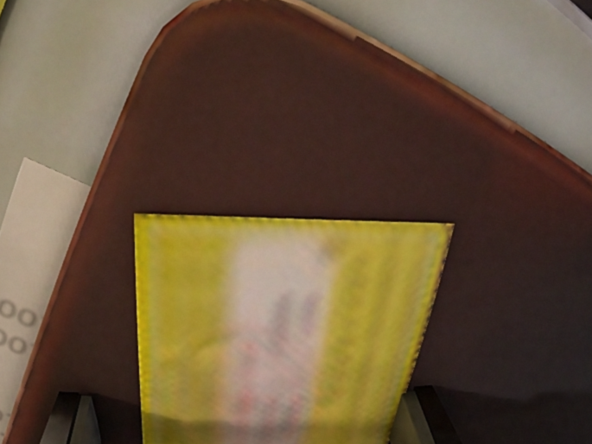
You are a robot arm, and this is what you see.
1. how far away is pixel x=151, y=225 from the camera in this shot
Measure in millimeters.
It's about 89 millimeters away.
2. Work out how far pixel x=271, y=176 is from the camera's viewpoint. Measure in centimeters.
Its depth is about 8.9 centimeters.
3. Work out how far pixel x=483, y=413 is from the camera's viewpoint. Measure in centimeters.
Estimated at 12.4 centimeters.
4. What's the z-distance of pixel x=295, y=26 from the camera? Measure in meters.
About 0.079 meters from the camera.
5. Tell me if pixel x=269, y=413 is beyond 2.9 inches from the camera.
Yes
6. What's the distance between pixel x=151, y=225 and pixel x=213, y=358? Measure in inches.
Around 1.2 inches, point to point.
